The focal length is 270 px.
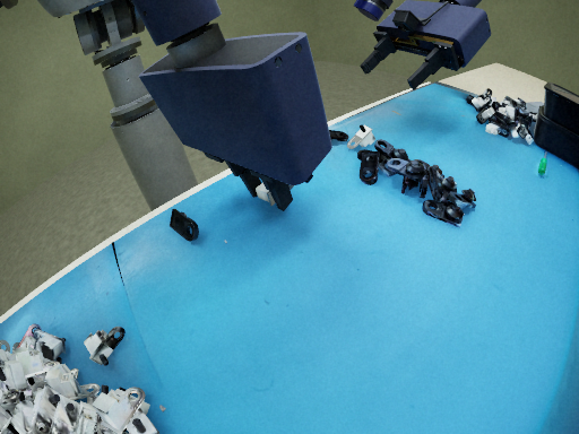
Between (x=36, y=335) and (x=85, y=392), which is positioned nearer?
(x=85, y=392)

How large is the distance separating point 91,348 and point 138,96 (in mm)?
552

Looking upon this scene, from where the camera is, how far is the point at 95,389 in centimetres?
12.9

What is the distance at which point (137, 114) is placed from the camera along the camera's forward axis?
1.692 ft

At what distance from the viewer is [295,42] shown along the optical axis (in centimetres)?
11.2

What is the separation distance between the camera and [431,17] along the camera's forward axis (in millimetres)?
250

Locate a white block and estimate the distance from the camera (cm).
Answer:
[68, 417], 9.5 cm

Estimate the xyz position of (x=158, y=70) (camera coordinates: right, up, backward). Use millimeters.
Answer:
(-96, 108, -159)

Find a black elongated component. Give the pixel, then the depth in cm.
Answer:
(183, 227), 25.3 cm

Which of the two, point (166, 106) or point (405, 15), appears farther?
point (405, 15)

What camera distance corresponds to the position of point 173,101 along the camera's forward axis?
0.17 m

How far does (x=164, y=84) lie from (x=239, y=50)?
7.0 cm

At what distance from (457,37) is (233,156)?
28.7 cm

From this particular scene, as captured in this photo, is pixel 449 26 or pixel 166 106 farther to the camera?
pixel 449 26

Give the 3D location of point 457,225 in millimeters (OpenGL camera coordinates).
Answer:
(162, -8, -222)

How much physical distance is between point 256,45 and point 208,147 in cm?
10.1

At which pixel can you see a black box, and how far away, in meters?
[555,141], 0.282 meters

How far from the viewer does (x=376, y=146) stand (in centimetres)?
29.9

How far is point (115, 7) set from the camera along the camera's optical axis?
0.35 meters

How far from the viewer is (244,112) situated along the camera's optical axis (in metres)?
0.13
